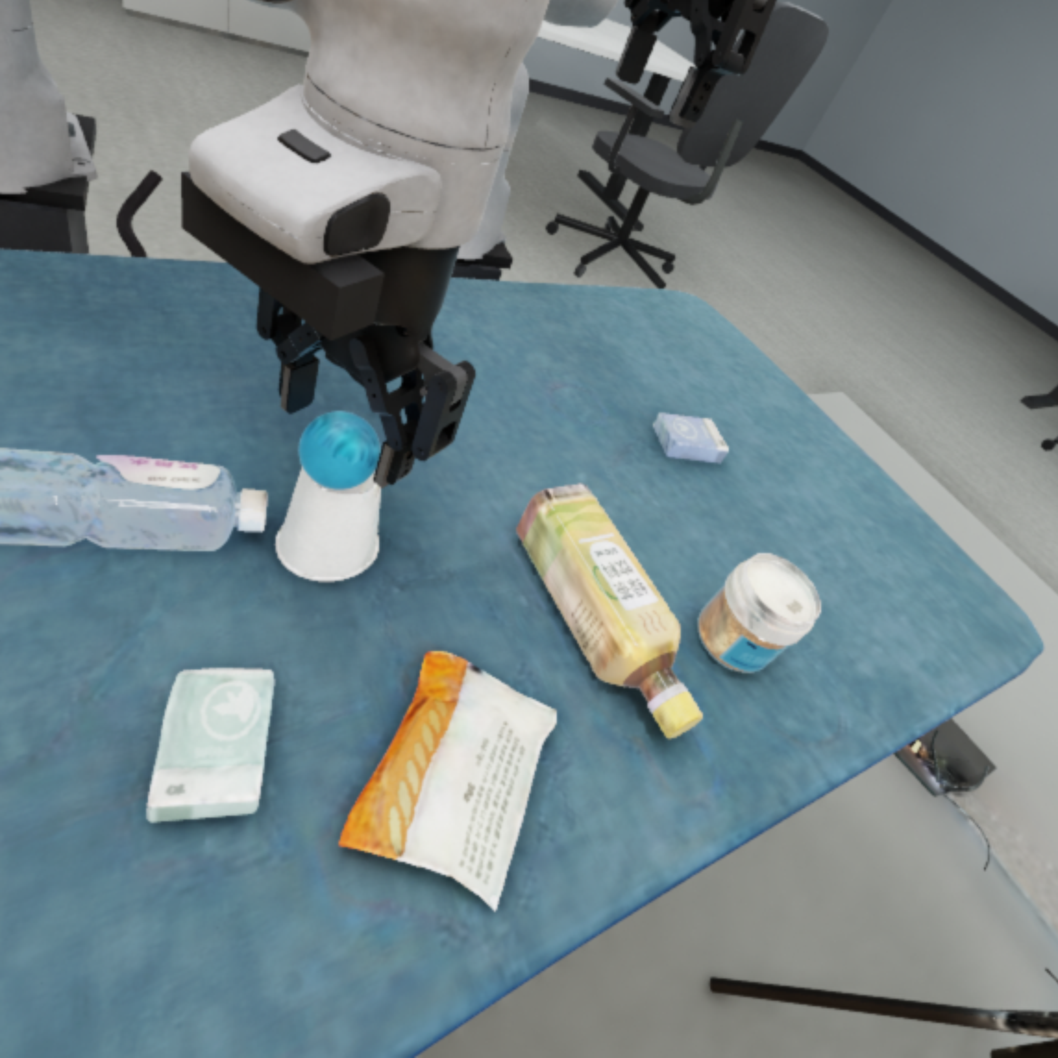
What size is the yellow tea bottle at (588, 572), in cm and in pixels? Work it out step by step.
Real size ~ 18.3 cm
Edge pixels: (538, 492), (669, 699)
Size in the image = sqrt((669 - 538)**2 + (699 - 492)**2) = 245 px
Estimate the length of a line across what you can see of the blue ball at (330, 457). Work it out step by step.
Real size ~ 5.1 cm
Edge pixels: (311, 478), (367, 421)
Size in the image = sqrt((367 - 311)**2 + (478 - 421)**2) = 80 px
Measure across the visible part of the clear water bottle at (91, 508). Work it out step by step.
Real size ~ 5.0 cm
Edge pixels: (90, 541), (93, 464)
Size in the image = sqrt((93 - 90)**2 + (541 - 464)**2) = 77 px
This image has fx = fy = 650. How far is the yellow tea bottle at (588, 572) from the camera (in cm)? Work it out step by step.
Depth = focal length * real size / size in the image = 650 * 18.3 / 245 = 48.6 cm
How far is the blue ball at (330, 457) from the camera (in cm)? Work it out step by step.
Depth = focal length * real size / size in the image = 650 * 5.1 / 80 = 41.4 cm
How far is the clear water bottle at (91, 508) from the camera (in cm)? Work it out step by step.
Depth = focal length * real size / size in the image = 650 * 5.0 / 77 = 42.2 cm
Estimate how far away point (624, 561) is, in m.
0.503
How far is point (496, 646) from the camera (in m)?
0.482
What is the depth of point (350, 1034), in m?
0.306
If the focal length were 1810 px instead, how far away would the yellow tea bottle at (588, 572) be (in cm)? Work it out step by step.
Depth = focal length * real size / size in the image = 1810 * 18.3 / 245 = 135.2 cm
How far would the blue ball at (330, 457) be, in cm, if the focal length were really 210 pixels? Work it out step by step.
Depth = focal length * real size / size in the image = 210 * 5.1 / 80 = 13.4 cm
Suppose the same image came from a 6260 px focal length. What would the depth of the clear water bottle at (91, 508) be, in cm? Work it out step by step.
Depth = focal length * real size / size in the image = 6260 * 5.0 / 77 = 406.5 cm
